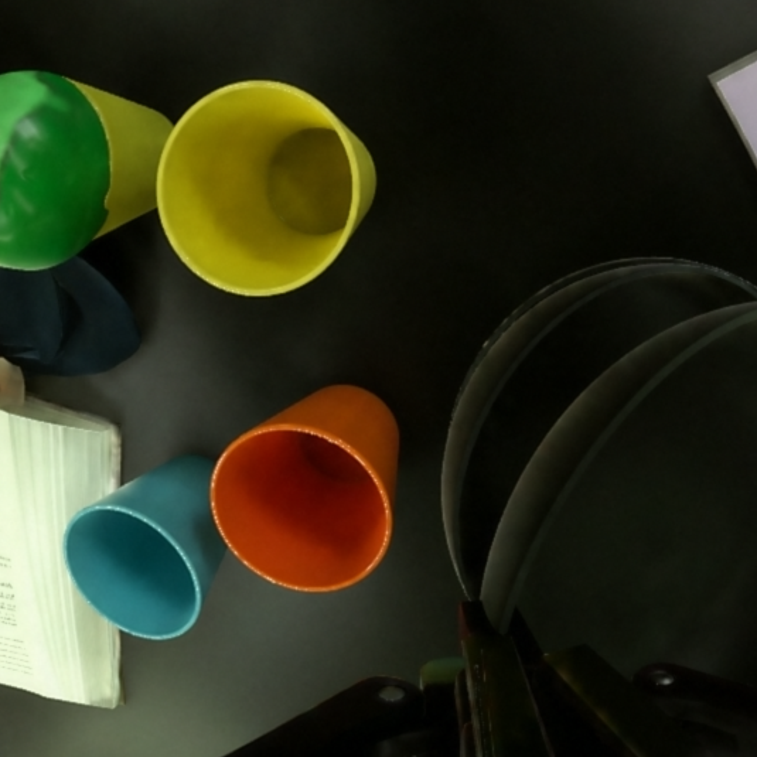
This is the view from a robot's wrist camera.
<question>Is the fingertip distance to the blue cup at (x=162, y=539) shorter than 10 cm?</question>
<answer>No.</answer>
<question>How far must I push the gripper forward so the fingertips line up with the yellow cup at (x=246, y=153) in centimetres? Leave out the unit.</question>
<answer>13.2</answer>
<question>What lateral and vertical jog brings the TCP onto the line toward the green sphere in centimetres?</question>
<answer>left: 14.7 / up: 13.1</answer>
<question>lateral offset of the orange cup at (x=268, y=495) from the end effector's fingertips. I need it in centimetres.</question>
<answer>left: 7.7</answer>
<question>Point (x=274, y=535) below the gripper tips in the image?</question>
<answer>No.</answer>
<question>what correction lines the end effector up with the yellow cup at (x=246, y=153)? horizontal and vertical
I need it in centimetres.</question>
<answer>left: 8.3 / up: 15.8</answer>
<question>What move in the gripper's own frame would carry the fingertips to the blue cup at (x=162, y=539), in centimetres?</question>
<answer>left: 15.0 / down: 3.8 / forward: 20.8</answer>
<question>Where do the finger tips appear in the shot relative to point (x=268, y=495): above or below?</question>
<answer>Below.</answer>
